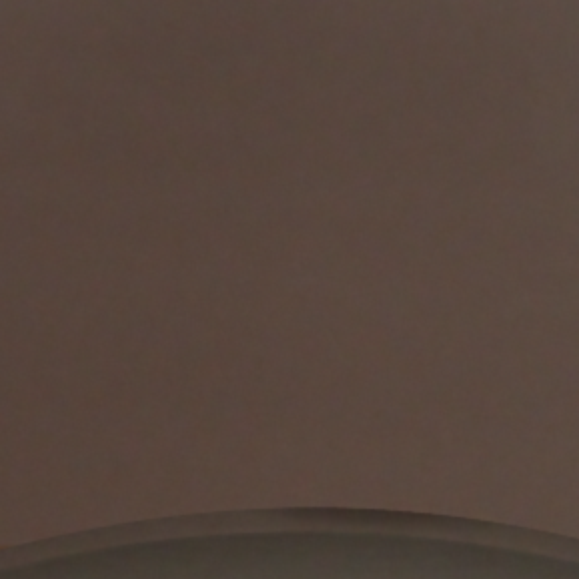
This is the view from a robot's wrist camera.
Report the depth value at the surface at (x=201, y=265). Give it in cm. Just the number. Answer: 2.4
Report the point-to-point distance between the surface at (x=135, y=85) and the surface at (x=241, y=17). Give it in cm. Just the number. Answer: 0.7
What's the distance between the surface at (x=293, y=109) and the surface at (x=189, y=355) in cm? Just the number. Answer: 1.3
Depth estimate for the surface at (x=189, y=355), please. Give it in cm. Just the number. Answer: 2.1
